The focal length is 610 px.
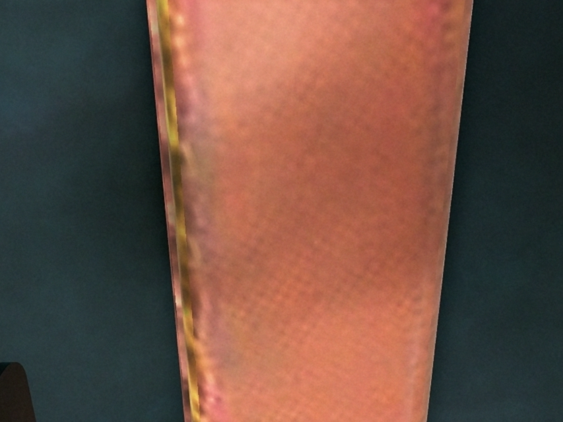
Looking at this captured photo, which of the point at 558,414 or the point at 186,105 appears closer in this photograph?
the point at 186,105

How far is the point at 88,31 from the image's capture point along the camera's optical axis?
0.344ft

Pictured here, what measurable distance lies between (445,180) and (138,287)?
0.067m

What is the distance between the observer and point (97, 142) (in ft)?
0.370

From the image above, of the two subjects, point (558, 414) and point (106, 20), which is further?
point (558, 414)

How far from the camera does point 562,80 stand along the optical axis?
10.9 centimetres

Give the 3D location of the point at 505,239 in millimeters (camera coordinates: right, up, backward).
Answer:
(45, -6, -121)

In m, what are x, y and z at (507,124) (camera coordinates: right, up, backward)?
(0.042, 0.016, -0.112)

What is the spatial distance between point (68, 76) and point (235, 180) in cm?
4.1

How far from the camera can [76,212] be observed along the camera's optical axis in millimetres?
118

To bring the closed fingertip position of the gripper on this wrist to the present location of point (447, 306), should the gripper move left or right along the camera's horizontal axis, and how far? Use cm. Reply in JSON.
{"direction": "right", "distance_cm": 3.0}

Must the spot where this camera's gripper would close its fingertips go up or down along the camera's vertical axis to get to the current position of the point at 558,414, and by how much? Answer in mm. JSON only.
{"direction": "down", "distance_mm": 20}

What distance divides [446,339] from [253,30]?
8.2cm

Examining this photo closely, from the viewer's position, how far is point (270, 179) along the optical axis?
3.49 inches

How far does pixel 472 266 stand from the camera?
0.123m

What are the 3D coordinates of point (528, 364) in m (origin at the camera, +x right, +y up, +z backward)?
(0.054, -0.034, -0.133)

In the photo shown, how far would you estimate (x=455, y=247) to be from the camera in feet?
0.399

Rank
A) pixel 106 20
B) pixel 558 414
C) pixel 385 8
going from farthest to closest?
pixel 558 414 > pixel 106 20 > pixel 385 8

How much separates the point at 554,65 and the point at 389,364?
0.060 metres

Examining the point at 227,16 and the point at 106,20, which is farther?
the point at 106,20

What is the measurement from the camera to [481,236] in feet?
0.396

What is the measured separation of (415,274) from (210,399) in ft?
0.136

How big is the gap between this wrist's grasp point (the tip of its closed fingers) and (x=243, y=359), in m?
0.020

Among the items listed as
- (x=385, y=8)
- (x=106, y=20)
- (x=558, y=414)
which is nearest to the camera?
(x=385, y=8)

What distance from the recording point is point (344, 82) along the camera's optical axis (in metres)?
0.083

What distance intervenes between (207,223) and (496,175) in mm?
58

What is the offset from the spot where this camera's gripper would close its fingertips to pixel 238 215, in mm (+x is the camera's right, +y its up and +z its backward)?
(-11, 26, -6)
